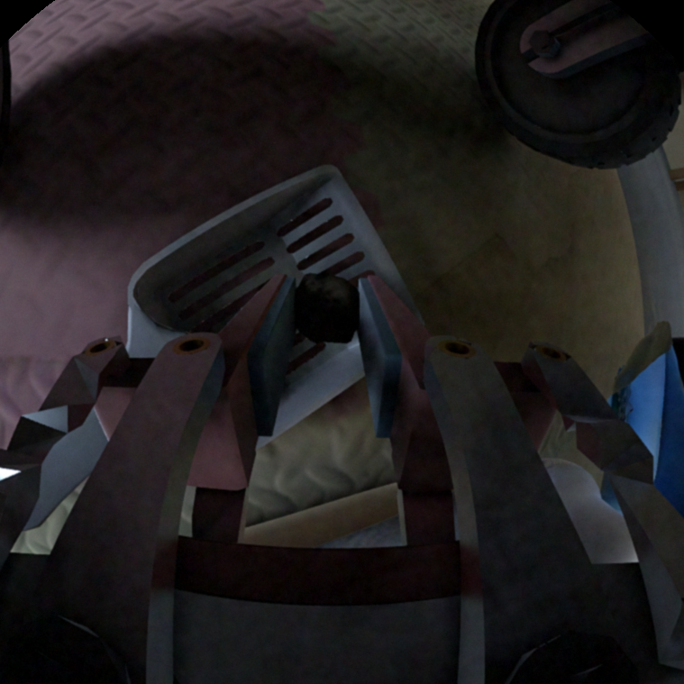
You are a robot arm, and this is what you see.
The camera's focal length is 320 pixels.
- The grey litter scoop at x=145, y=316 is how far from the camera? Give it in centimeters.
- 9.7 centimetres
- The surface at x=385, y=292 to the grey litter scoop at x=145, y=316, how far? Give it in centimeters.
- 8.0 centimetres
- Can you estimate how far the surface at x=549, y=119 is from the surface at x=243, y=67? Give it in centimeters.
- 20.6 centimetres
